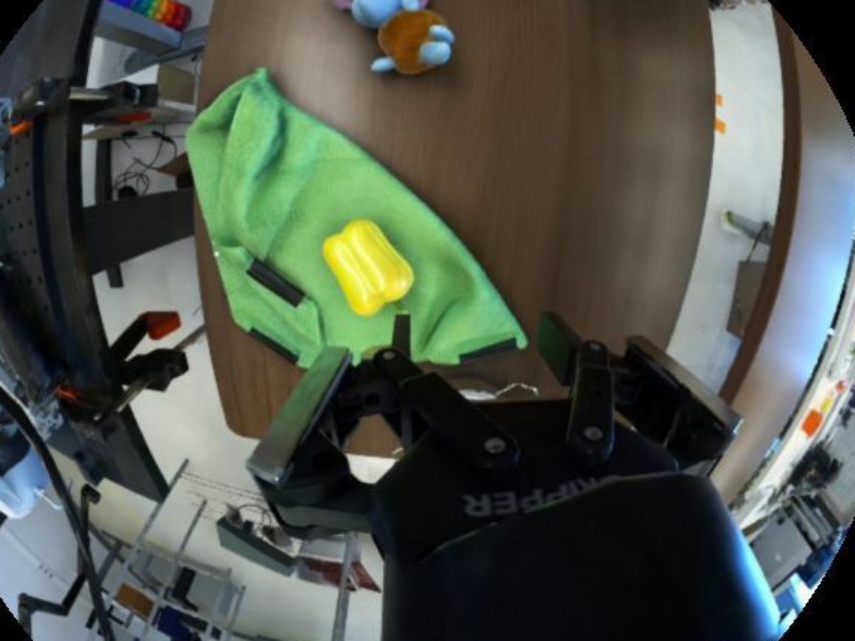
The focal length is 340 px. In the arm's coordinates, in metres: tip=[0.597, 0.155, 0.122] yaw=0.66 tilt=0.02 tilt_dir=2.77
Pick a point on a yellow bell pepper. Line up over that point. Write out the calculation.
Yellow bell pepper: pixel (388, 277)
Going straight down, the gripper lands at: (457, 280)
Error right in the picture ≈ -0.046 m
Error up in the picture ≈ 0.016 m
Picture right, in the arm's axes = (cos(yaw), sin(yaw)) = (cos(0.66), sin(0.66)) = (0.790, 0.613)
Picture up, in the arm's axes = (-sin(yaw), cos(yaw)) = (-0.613, 0.790)
Move = error right × picture right + error up × picture up = -0.046 × (0.790, 0.613) + 0.016 × (-0.613, 0.790) = (-0.046, -0.016) m
Goal = tip + move = (0.597, 0.155) + (-0.046, -0.016) = (0.551, 0.139) m
Length of the move = √((-0.046)² + (-0.016)²) = 0.049 m
Lined up already (within 0.02 m)? 0.049 ≥ 0.02, so no
